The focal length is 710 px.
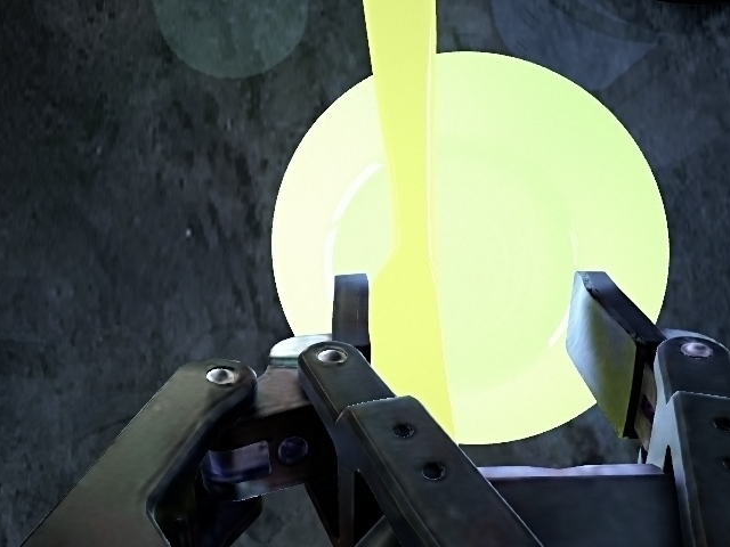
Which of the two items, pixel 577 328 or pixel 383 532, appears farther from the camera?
pixel 577 328

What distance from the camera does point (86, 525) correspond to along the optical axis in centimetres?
8.4

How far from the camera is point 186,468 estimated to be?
99 mm

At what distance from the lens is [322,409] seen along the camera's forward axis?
110 mm

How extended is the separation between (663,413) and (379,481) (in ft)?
0.166

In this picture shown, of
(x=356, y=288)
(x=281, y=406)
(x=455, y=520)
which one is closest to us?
(x=455, y=520)

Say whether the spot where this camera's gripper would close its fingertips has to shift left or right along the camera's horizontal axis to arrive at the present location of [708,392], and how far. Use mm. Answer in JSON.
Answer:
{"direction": "right", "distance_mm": 30}

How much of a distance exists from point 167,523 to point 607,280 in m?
0.107

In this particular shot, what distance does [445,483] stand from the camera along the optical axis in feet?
0.277

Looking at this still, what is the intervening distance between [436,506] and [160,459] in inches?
1.55

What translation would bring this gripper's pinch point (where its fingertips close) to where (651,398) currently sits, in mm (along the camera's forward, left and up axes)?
(-42, -28, -15)

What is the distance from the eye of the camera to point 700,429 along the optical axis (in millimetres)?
96

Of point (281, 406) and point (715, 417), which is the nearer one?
point (715, 417)

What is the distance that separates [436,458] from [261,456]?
0.042 meters

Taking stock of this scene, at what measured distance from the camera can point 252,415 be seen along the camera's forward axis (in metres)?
0.116

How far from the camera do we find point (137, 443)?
99 millimetres

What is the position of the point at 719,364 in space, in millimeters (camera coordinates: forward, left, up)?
(120, -59, -15)

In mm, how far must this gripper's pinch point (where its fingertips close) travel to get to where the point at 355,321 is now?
40

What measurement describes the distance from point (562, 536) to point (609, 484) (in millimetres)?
13

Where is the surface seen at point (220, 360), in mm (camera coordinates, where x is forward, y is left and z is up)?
(120, 24, -15)

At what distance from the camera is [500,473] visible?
99 mm

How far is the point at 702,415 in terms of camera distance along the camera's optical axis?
0.099 meters

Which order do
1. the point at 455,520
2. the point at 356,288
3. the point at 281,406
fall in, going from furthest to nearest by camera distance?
the point at 356,288 > the point at 281,406 > the point at 455,520

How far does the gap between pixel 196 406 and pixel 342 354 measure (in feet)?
0.088

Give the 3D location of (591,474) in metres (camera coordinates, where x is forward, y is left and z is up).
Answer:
(0.099, -0.031, -0.028)

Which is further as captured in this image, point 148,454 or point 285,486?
point 285,486
